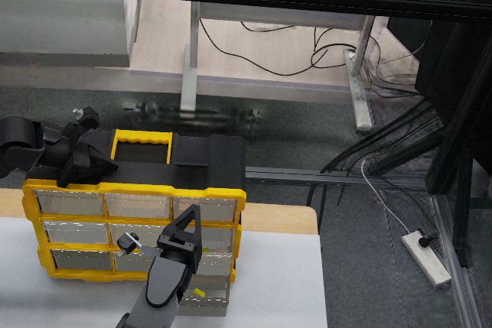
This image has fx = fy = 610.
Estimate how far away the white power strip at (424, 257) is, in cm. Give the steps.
True size: about 22.1 cm
Edges: (408, 234), (443, 284)
Apparent size = sqrt((443 - 408)^2 + (284 - 234)^2) = 61 px
Distance from the camera = focal length * true size / apparent size = 610 * 22.1 / 61 = 221.0 cm
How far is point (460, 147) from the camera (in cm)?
216.6
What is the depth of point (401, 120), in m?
2.69
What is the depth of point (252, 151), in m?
2.47
